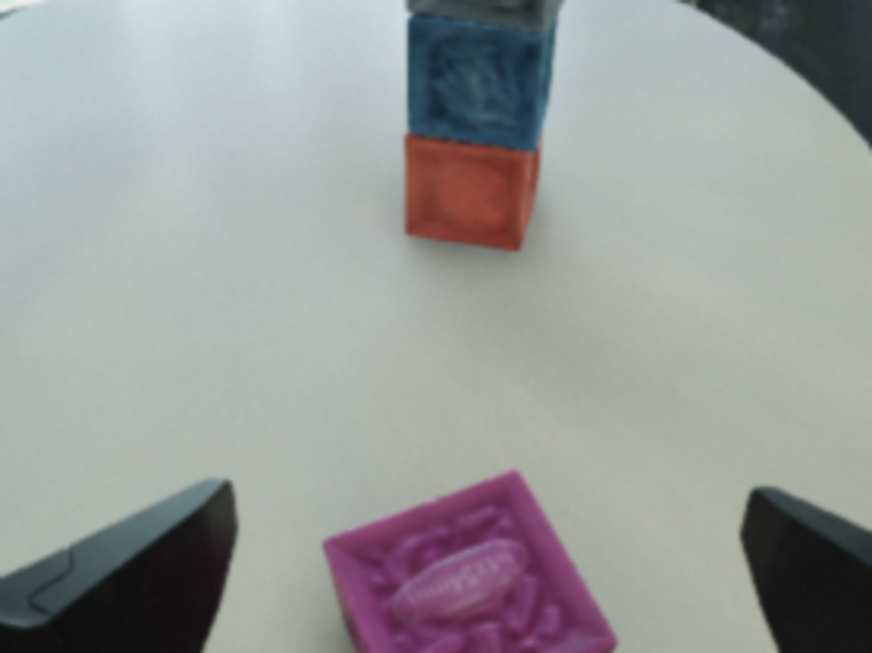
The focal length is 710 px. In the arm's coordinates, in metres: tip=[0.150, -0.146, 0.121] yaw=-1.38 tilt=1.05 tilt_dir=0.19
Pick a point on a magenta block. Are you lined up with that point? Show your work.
Magenta block: pixel (459, 598)
Where the gripper would land if lowered vertically: (476, 635)
Offset right in the picture ≈ -0.005 m
Offset up in the picture ≈ 0.008 m
Picture right, in the arm's axes = (cos(yaw), sin(yaw)) = (cos(-1.38), sin(-1.38)) = (0.190, -0.982)
Picture up, in the arm's axes = (-sin(yaw), cos(yaw)) = (0.982, 0.190)
Move = offset right × picture right + offset up × picture up = -0.005 × (0.190, -0.982) + 0.008 × (0.982, 0.190) = (0.007, 0.006) m
Goal = tip + move = (0.150, -0.146) + (0.007, 0.006) = (0.157, -0.140) m
Distance to move = √(0.007² + 0.006²) = 0.009 m
Lined up (within 0.02 m)? 0.009 < 0.02, so yes
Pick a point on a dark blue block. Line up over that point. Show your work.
Dark blue block: pixel (443, 54)
Where the gripper would land if lowered vertically: (476, 635)
Offset right in the picture ≈ -0.010 m
Offset up in the picture ≈ 0.207 m
Picture right, in the arm's axes = (cos(yaw), sin(yaw)) = (cos(-1.38), sin(-1.38)) = (0.190, -0.982)
Picture up, in the arm's axes = (-sin(yaw), cos(yaw)) = (0.982, 0.190)
Move = offset right × picture right + offset up × picture up = -0.010 × (0.190, -0.982) + 0.207 × (0.982, 0.190) = (0.201, 0.049) m
Goal = tip + move = (0.150, -0.146) + (0.201, 0.049) = (0.351, -0.097) m
Distance to move = √(0.201² + 0.049²) = 0.207 m
Lined up to begin with (within 0.02 m)? 0.207 ≥ 0.02, so no
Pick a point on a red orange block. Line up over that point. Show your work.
Red orange block: pixel (481, 208)
Where the gripper would land if lowered vertically: (476, 635)
Offset right in the picture ≈ 0.007 m
Offset up in the picture ≈ 0.202 m
Picture right, in the arm's axes = (cos(yaw), sin(yaw)) = (cos(-1.38), sin(-1.38)) = (0.190, -0.982)
Picture up, in the arm's axes = (-sin(yaw), cos(yaw)) = (0.982, 0.190)
Move = offset right × picture right + offset up × picture up = 0.007 × (0.190, -0.982) + 0.202 × (0.982, 0.190) = (0.200, 0.032) m
Goal = tip + move = (0.150, -0.146) + (0.200, 0.032) = (0.350, -0.114) m
Distance to move = √(0.200² + 0.032²) = 0.203 m
Lined up to begin with (within 0.02 m)? 0.203 ≥ 0.02, so no
